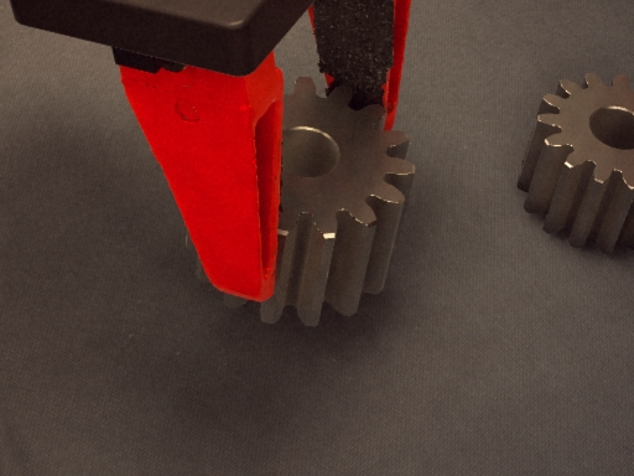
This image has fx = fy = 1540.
Query: how far away is the gear seen at x=572, y=154 from the camera in this shot
In m, please. Tell me briefly.
Result: 0.385 m, roughly.
Query: In this picture, how far from the camera is the spot at pixel x=47, y=115, in m? Tell me briefly.
Result: About 0.408 m.
Query: Distance of the spot at pixel x=336, y=257 from the lens, in m? Tell me briefly.
Result: Estimated at 0.349 m.
Query: Please determine how far apart the spot at pixel x=47, y=115 and the gear seen at x=572, y=154 are. In m, please. Tell me briefly.
Result: Looks like 0.138 m.
Query: Now find how far the spot at pixel x=95, y=213 is from the spot at pixel x=182, y=274. In m, please. Answer in a sentence.
Result: The distance is about 0.029 m.
Query: From this vantage point, how far off is the spot at pixel x=0, y=21, in m? Answer in a sentence.
Result: That's 0.431 m.
